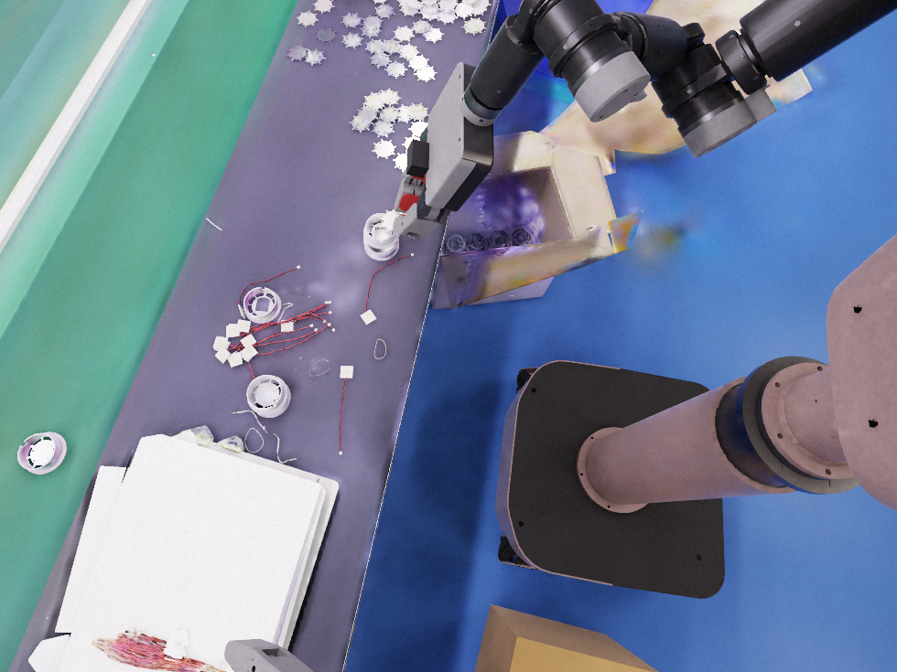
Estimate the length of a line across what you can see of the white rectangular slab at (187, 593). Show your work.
Actual size ~ 24.2 cm
Edges: (96, 563), (278, 623)
Apparent size = sqrt((278 - 96)**2 + (623 - 563)**2) = 192 px
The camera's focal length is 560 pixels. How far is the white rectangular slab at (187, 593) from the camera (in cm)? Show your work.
Distance from the camera = focal length * actual size / apparent size = 560 * 24.2 / 192 = 70.6 cm
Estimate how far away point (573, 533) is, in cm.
124.9
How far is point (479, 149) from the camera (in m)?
0.61
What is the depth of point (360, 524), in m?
0.77
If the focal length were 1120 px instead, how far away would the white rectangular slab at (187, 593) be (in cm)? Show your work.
Distance from the camera = focal length * actual size / apparent size = 1120 * 24.2 / 192 = 141.2 cm
